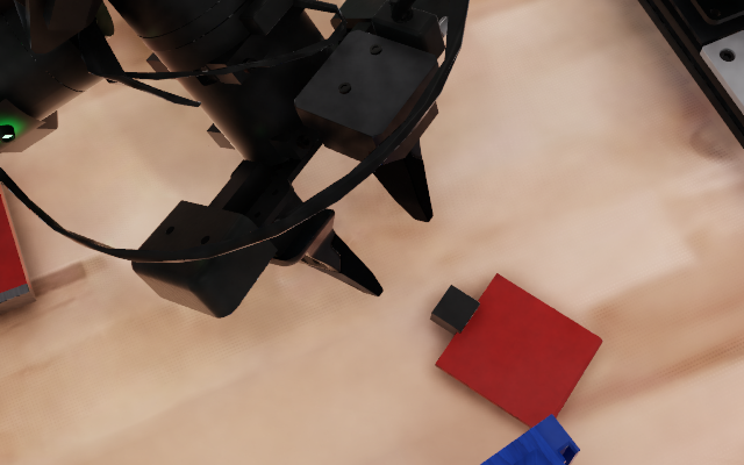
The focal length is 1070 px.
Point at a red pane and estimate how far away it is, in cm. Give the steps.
Location: (535, 352)
Edge pixels: (438, 303), (574, 388)
Size in the image = √((574 - 438)² + (388 - 303)²) = 160 px
Real size ≈ 7.6 cm
Depth = focal length × real size / size in the image = 1070 × 7.6 / 160 = 50.8 cm
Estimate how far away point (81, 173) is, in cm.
56.3
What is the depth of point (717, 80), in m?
0.56
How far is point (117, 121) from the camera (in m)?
0.58
